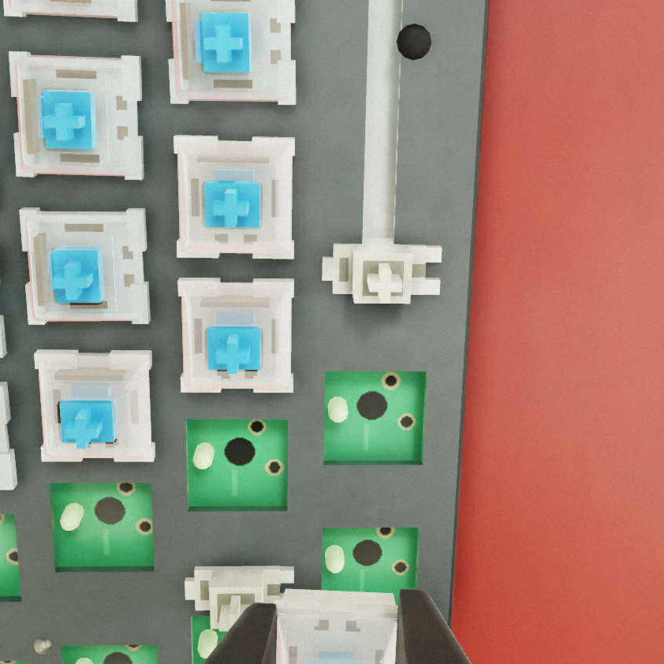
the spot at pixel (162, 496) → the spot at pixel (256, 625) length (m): 0.037
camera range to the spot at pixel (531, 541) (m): 0.155
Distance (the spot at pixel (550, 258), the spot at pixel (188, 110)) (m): 0.058
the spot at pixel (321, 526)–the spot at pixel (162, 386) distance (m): 0.030
